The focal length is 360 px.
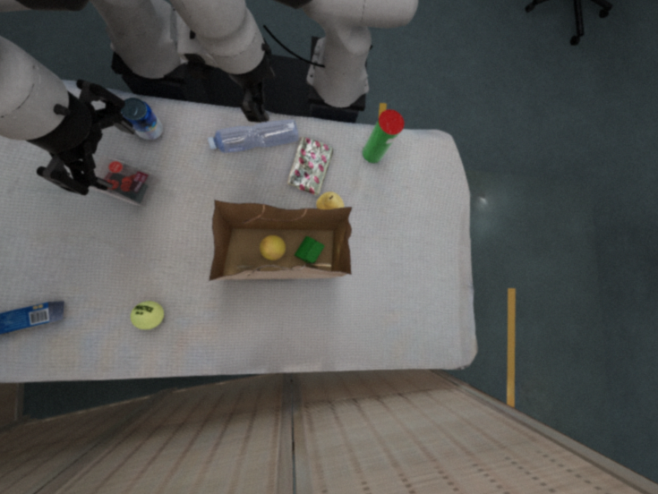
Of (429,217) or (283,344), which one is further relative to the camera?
(429,217)

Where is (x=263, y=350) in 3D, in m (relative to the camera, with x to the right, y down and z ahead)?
(-0.161, 0.270, 0.964)

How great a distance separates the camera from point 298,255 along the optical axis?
96.6 cm

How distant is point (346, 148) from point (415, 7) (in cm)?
41.5

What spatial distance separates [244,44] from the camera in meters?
0.540

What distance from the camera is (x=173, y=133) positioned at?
1014 millimetres

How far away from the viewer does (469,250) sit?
1.064 meters

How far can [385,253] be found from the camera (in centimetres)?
103.6

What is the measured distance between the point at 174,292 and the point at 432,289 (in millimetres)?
700

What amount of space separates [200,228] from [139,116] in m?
0.294

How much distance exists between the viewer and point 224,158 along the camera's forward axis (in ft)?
3.347

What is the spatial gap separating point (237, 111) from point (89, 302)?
2.004 ft

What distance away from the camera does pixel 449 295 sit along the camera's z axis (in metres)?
1.036

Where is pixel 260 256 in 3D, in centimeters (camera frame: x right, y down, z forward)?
(-17.6, 2.6, 99.5)

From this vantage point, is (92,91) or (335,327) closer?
(92,91)

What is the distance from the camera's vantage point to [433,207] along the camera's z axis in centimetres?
107.0

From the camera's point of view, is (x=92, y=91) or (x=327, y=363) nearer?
(x=92, y=91)
